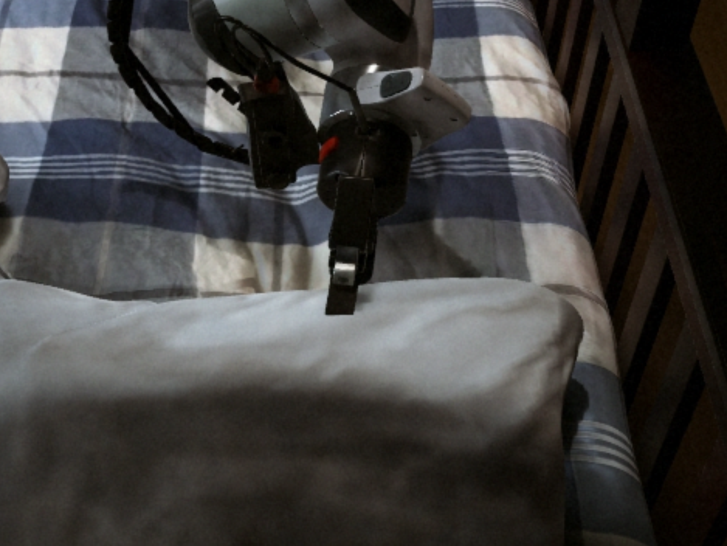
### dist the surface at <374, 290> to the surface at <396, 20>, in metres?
Best guess: 0.223 metres.

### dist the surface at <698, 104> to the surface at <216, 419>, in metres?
Best guess: 0.419 metres.

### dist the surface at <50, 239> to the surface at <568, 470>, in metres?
Best guess: 0.494 metres.

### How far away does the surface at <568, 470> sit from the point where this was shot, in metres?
0.803 metres, roughly.

